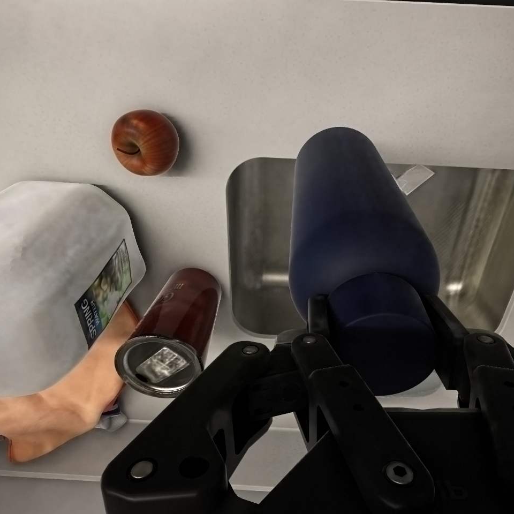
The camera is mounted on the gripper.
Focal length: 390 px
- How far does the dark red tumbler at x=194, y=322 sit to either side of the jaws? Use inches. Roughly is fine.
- left 6 in
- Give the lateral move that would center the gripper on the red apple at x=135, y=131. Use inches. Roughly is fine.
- left 7 in
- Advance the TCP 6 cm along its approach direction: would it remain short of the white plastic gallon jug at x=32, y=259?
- yes
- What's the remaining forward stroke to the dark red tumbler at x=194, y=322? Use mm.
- approx. 222 mm
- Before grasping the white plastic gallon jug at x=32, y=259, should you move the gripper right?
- no
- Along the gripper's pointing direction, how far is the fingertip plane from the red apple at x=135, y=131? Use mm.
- approx. 221 mm
